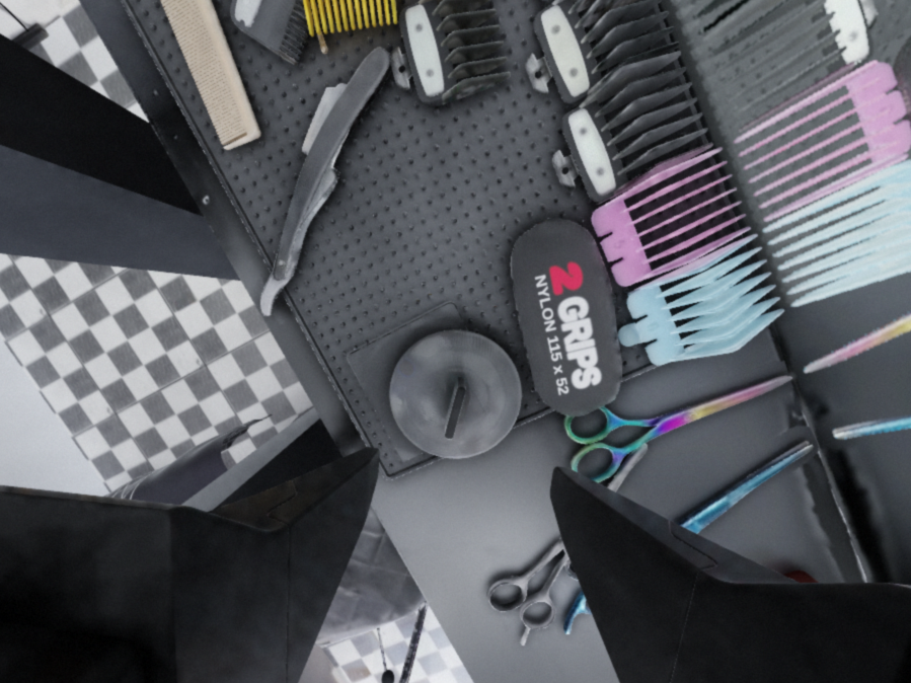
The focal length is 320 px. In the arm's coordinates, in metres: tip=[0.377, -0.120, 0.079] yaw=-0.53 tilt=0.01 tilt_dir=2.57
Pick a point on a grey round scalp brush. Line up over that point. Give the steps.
Grey round scalp brush: pixel (438, 408)
Spot straight below the gripper: (459, 401)
Error right in the image ~ -0.011 m
Error up in the image ~ -0.005 m
Image right, in the arm's axes = (cos(yaw), sin(yaw)) = (cos(-0.53), sin(-0.53)) = (0.863, -0.506)
Image up, in the arm's axes = (-sin(yaw), cos(yaw)) = (0.506, 0.863)
Move = error right * image right + error up * image up = -0.011 * (0.863, -0.506) + (-0.005) * (0.506, 0.863) = (-0.012, 0.001) m
New position = tip + move = (0.377, -0.120) + (-0.012, 0.001) = (0.365, -0.119) m
Distance to move = sqrt((-0.012)**2 + 0.001**2) = 0.012 m
Lined up to begin with (within 0.02 m)? 0.012 < 0.02, so yes
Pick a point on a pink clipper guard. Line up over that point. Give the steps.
Pink clipper guard: pixel (640, 269)
Spot straight below the gripper: (459, 401)
Error right in the image ~ 0.094 m
Error up in the image ~ 0.082 m
Image right, in the arm's axes = (cos(yaw), sin(yaw)) = (cos(-0.53), sin(-0.53)) = (0.863, -0.506)
Image up, in the arm's axes = (-sin(yaw), cos(yaw)) = (0.506, 0.863)
Move = error right * image right + error up * image up = 0.094 * (0.863, -0.506) + 0.082 * (0.506, 0.863) = (0.123, 0.023) m
New position = tip + move = (0.377, -0.120) + (0.123, 0.023) = (0.500, -0.097) m
Distance to move = sqrt(0.123**2 + 0.023**2) = 0.125 m
Lined up to begin with (within 0.02 m)? 0.125 >= 0.02, so no
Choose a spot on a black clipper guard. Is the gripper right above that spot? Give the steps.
Black clipper guard: pixel (597, 143)
Spot straight below the gripper: (459, 401)
Error right in the image ~ 0.059 m
Error up in the image ~ 0.144 m
Image right, in the arm's axes = (cos(yaw), sin(yaw)) = (cos(-0.53), sin(-0.53)) = (0.863, -0.506)
Image up, in the arm's axes = (-sin(yaw), cos(yaw)) = (0.506, 0.863)
Move = error right * image right + error up * image up = 0.059 * (0.863, -0.506) + 0.144 * (0.506, 0.863) = (0.124, 0.094) m
New position = tip + move = (0.377, -0.120) + (0.124, 0.094) = (0.501, -0.026) m
Distance to move = sqrt(0.124**2 + 0.094**2) = 0.156 m
Lined up (within 0.02 m)? 0.156 >= 0.02, so no
